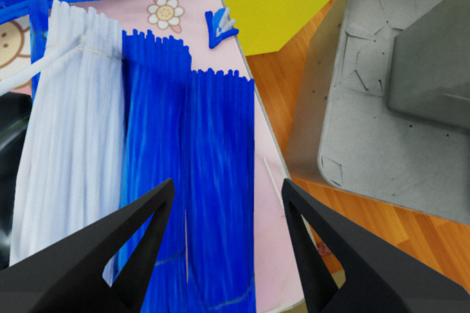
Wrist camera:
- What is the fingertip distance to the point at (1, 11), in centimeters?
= 35.2
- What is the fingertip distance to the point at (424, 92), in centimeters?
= 33.7
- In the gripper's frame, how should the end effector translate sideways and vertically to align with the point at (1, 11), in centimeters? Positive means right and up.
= [-28.6, 12.8]
